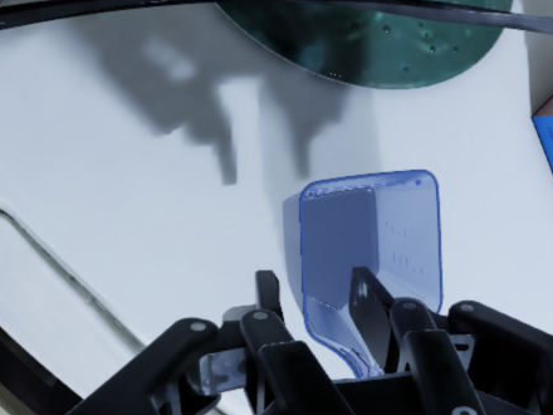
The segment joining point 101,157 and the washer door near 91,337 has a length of 11.6 centimeters.
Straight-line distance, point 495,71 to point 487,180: 7.4 centimeters.
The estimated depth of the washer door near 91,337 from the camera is 23.7 centimeters.
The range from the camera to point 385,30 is 21.5 centimeters.
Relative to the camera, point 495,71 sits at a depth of 24.4 centimeters.
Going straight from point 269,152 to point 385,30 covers 9.7 centimeters.
